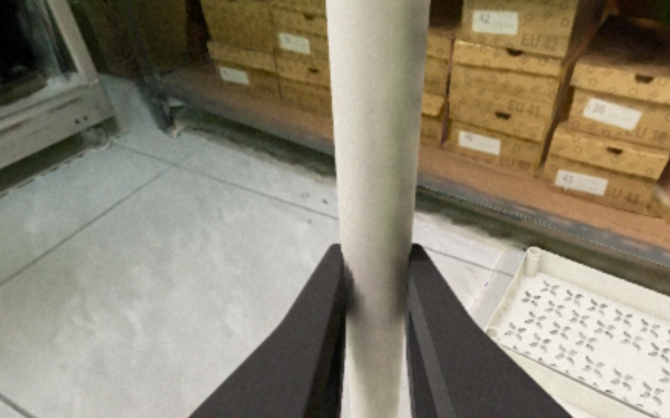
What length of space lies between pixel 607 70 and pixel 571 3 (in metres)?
0.101

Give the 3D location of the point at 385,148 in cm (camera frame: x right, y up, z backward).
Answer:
(0.8, 1.0, -7.4)

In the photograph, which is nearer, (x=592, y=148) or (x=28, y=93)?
(x=592, y=148)

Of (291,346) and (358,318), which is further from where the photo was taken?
(358,318)

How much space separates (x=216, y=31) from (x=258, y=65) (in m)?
0.121

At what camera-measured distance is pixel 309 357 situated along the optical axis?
0.208 feet

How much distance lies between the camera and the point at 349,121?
73mm

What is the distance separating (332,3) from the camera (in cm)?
6.4

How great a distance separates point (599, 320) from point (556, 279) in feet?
0.285

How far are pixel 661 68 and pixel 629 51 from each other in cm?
6.3

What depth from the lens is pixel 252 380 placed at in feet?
0.195

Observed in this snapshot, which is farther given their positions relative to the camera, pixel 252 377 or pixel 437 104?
pixel 437 104

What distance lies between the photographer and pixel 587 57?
0.623 m

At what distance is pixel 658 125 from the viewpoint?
1.933 ft

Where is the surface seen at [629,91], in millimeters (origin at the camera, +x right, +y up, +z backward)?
(390, 155, -589)

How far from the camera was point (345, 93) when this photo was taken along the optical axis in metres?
0.071

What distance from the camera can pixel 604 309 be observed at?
2.137ft
